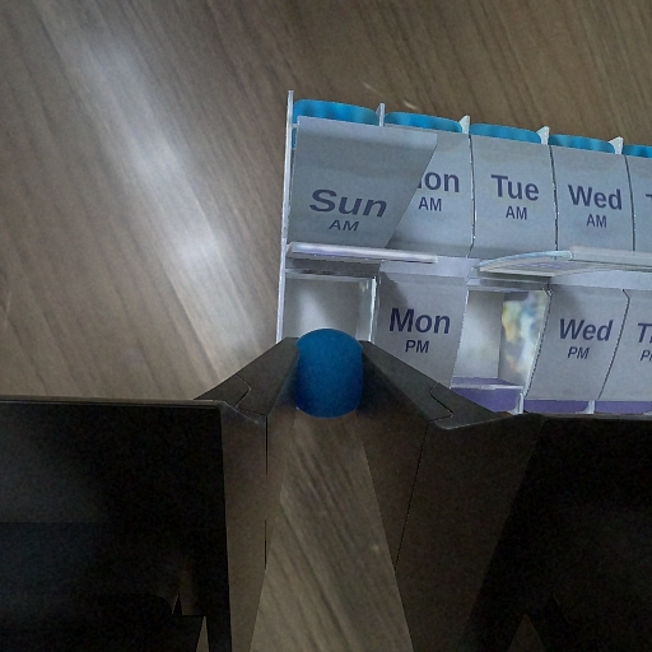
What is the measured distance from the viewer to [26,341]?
0.132m

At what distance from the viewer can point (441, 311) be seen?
4.96 inches

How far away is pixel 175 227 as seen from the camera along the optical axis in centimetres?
13.7

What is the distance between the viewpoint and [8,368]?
13.2 cm

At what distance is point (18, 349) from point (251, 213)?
0.321 ft

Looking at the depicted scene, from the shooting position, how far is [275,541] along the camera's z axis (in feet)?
0.493

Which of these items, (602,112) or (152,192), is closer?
(152,192)

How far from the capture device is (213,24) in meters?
0.135

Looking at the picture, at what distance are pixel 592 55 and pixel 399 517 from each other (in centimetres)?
20.4

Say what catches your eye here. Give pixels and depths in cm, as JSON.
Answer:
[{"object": "small blue ball", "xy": [327, 380], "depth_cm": 8.9}]

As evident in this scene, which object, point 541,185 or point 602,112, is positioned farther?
point 602,112

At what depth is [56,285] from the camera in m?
0.132

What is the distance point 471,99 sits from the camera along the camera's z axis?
5.94 inches

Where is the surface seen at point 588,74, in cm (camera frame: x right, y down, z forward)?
(11.4, -10.9, 15.8)

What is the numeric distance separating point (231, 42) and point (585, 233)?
0.148 meters

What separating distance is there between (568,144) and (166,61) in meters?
0.154

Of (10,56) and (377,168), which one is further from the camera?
(10,56)

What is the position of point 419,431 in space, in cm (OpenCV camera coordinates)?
(1.6, 1.8, 6.2)
